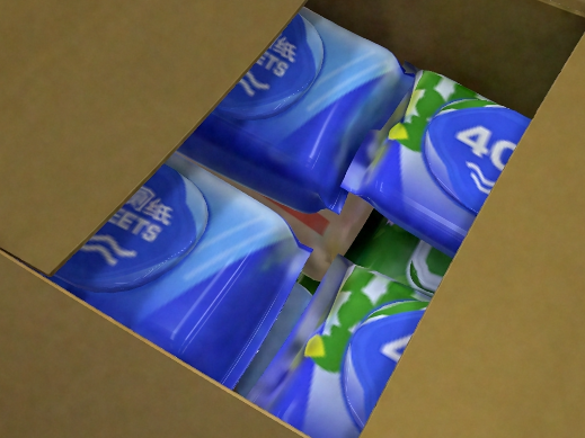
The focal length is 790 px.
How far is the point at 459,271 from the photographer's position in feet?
0.982

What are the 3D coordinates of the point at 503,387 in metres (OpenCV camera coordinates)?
(0.073, 0.059, 0.280)

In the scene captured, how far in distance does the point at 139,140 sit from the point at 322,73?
129 mm

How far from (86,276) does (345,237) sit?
0.184 meters

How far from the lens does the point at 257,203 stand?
14.49 inches

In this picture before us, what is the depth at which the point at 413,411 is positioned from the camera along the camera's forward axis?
26.9 centimetres

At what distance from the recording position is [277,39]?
1.388 ft

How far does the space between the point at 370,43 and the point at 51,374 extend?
0.257m

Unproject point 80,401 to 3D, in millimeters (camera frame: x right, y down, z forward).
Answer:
(-73, 63, 267)

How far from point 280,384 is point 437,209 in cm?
12.0

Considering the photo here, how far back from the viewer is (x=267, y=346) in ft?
1.380

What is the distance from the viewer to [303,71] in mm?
416

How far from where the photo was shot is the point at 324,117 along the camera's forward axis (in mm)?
411

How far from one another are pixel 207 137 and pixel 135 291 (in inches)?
4.50

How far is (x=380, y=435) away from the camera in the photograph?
263mm

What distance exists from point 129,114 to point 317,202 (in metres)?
0.126

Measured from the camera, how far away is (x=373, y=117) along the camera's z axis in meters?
0.441

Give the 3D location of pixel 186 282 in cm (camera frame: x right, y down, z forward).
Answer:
(-4.6, 2.7, 33.9)
